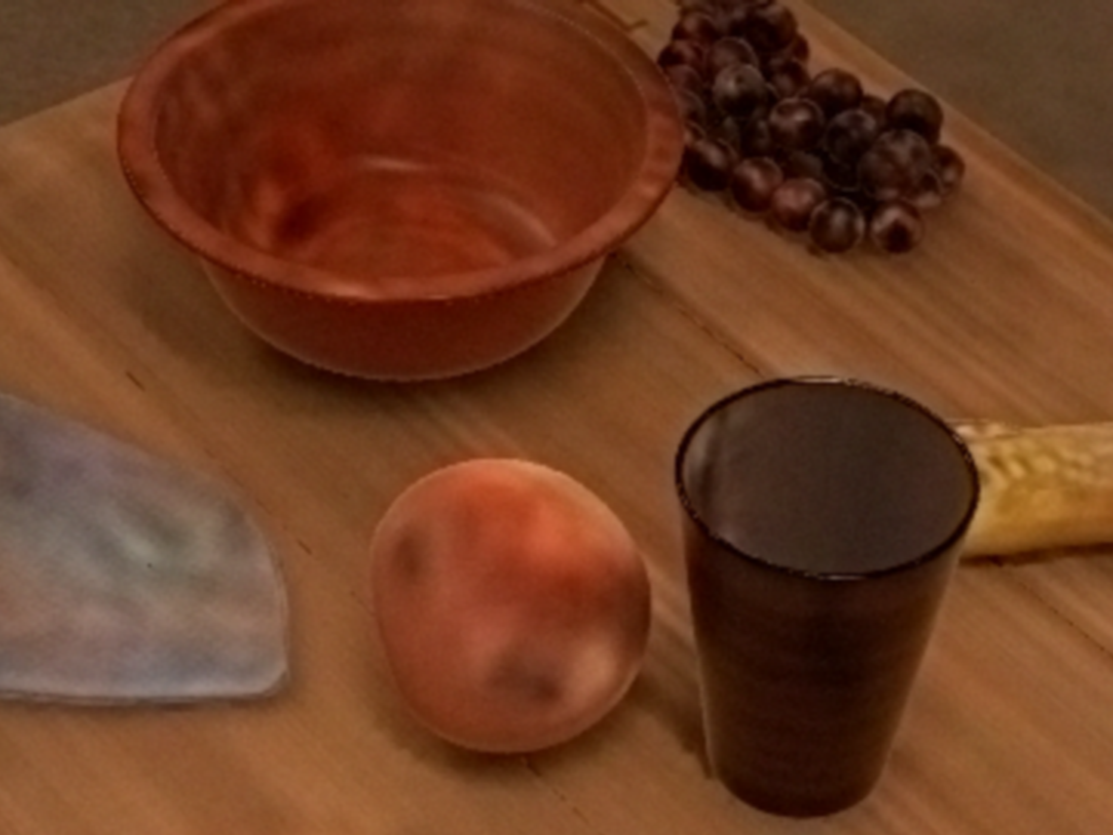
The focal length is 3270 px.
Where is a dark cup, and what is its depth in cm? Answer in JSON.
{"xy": [833, 586], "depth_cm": 77.7}
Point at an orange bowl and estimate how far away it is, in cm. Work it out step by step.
Position in the image: (433, 226)
Edges: (130, 189), (672, 189)
Apparent size = 672 − 130 = 542 px
Actual size ≈ 15.5 cm
Distance = focal length × actual size / apparent size = 3270 × 15.5 / 542 = 93.5 cm
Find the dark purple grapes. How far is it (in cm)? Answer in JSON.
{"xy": [914, 164], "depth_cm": 102.2}
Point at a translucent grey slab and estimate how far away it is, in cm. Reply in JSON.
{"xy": [195, 602], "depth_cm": 90.0}
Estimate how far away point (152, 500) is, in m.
0.927
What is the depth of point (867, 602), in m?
0.784
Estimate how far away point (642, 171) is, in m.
0.951
